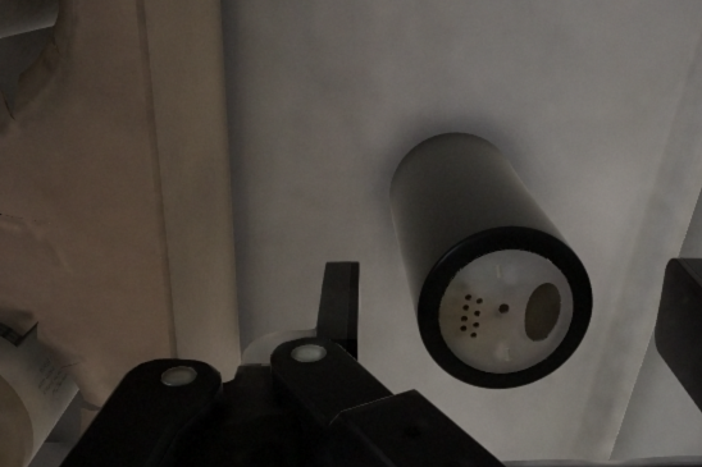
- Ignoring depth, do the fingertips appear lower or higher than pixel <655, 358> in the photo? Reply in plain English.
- In the photo, the fingertips appear higher than pixel <655, 358>.
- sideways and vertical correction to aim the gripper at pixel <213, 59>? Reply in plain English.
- Move 71mm to the left and 39mm up to align with pixel <213, 59>.
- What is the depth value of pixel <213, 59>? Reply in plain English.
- 206mm, roughly.
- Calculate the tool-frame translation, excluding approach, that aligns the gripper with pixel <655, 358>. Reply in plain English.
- The in-plane displacement from the gripper axis to pixel <655, 358> amounts to 89mm to the right and 90mm down.
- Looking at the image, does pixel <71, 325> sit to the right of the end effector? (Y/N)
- N
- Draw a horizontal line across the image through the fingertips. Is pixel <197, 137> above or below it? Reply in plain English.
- In the image, pixel <197, 137> is above the fingertips.
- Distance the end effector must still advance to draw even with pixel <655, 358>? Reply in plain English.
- Approx. 121mm.
